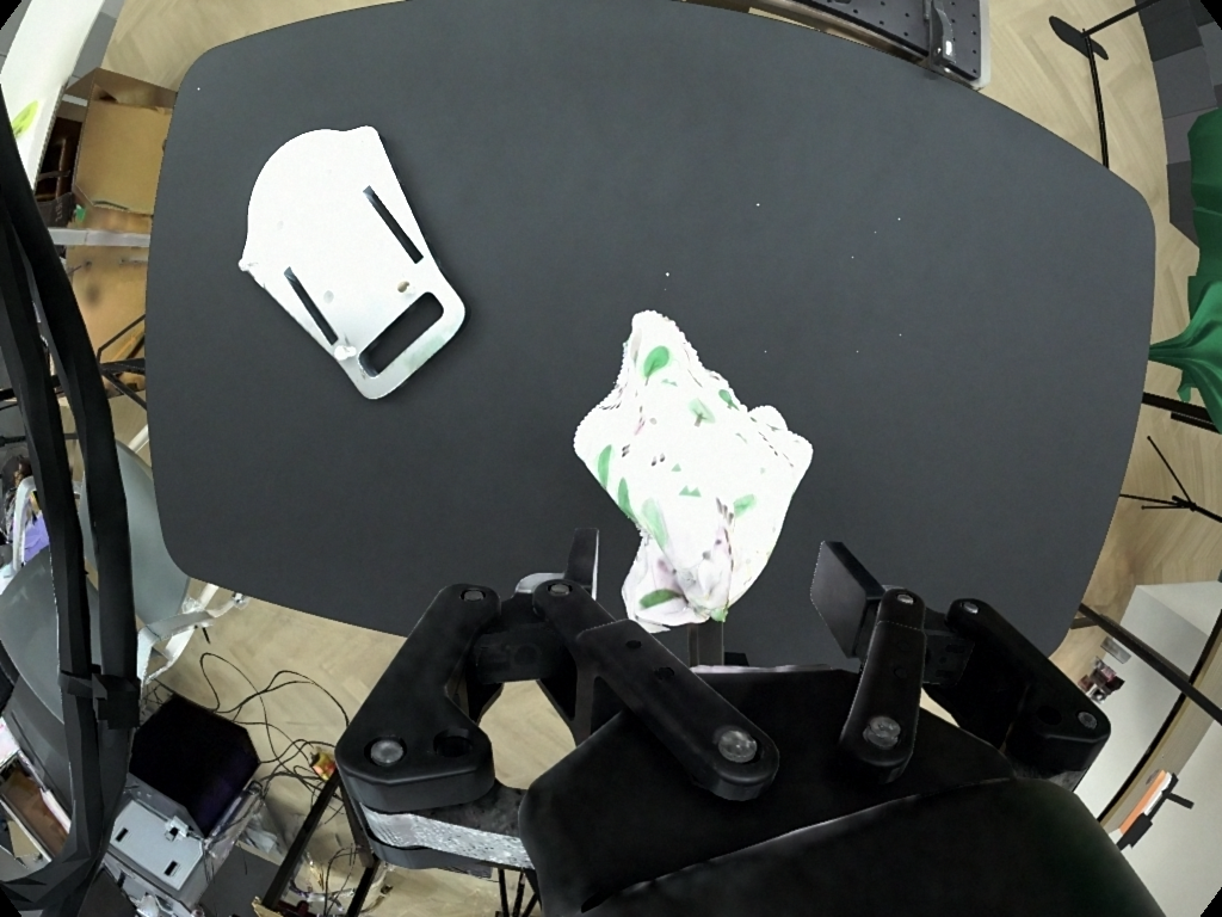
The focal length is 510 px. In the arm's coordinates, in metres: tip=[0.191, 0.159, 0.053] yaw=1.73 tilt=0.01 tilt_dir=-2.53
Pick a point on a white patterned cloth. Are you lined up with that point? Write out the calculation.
White patterned cloth: at (660, 414)
Going straight down, the gripper lands at: (686, 495)
Offset right in the image ≈ -0.016 m
Offset up in the image ≈ 0.038 m
Image right, in the arm's axes = (cos(yaw), sin(yaw)) = (cos(1.73), sin(1.73)) = (-0.159, 0.987)
Image up, in the arm's axes = (-sin(yaw), cos(yaw)) = (-0.987, -0.159)
Move = offset right * image right + offset up * image up = -0.016 * (-0.159, 0.987) + 0.038 * (-0.987, -0.159) = (-0.035, -0.022) m
Target = tip + move = (0.191, 0.159) + (-0.035, -0.022) = (0.156, 0.137) m
Distance to move = sqrt((-0.035)^2 + (-0.022)^2) = 0.041 m
Lined up (within 0.02 m)? 0.041 >= 0.02, so no
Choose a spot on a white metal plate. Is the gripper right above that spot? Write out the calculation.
White metal plate: at (360, 247)
Going straight down, the gripper lands at: (686, 495)
Offset right in the image ≈ -0.272 m
Offset up in the image ≈ 0.137 m
Image right, in the arm's axes = (cos(yaw), sin(yaw)) = (cos(1.73), sin(1.73)) = (-0.159, 0.987)
Image up, in the arm's axes = (-sin(yaw), cos(yaw)) = (-0.987, -0.159)
Move = offset right * image right + offset up * image up = -0.272 * (-0.159, 0.987) + 0.137 * (-0.987, -0.159) = (-0.092, -0.290) m
Target = tip + move = (0.191, 0.159) + (-0.092, -0.290) = (0.099, -0.131) m
Distance to move = sqrt((-0.092)^2 + (-0.290)^2) = 0.304 m
Lined up (within 0.02 m)? 0.304 >= 0.02, so no
